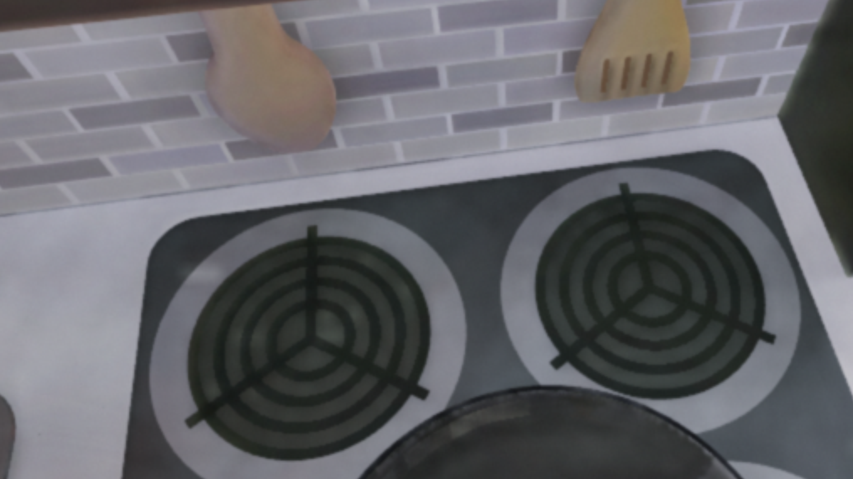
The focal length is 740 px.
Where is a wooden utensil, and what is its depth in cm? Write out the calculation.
Position in the image: (289, 79)
Endpoints: (205, 85), (330, 74)
Apparent size = √((330 - 205)² + (85 - 74)²) = 125 px
True size ≈ 4.2 cm
Distance = focal length · true size / apparent size = 740 · 4.2 / 125 = 24.9 cm
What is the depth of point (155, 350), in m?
0.278
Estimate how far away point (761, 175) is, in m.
0.322
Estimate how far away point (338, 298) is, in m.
0.289
